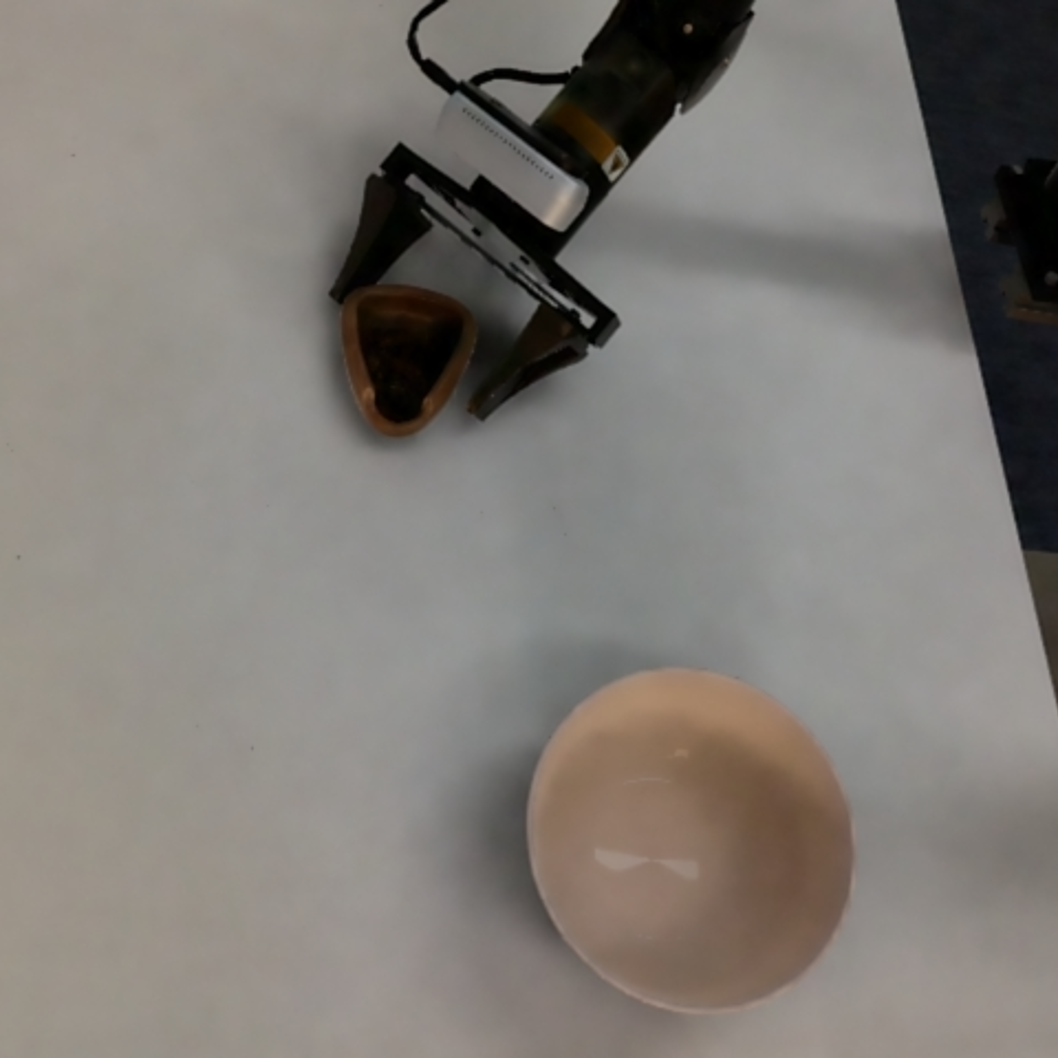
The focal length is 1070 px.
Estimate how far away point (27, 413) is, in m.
0.549
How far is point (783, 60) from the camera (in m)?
0.841
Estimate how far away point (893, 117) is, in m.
0.841
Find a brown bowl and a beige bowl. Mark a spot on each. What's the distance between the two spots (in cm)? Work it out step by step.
Brown bowl: at (408, 311), depth ≈ 62.5 cm
Beige bowl: at (686, 829), depth ≈ 52.6 cm
Difference across the image ≈ 31.6 cm
Depth difference = 62.5 - 52.6 = 9.9 cm
Distance = √(difference across the image² + depth difference²) = √(31.6² + 9.9²) = 33.1 cm
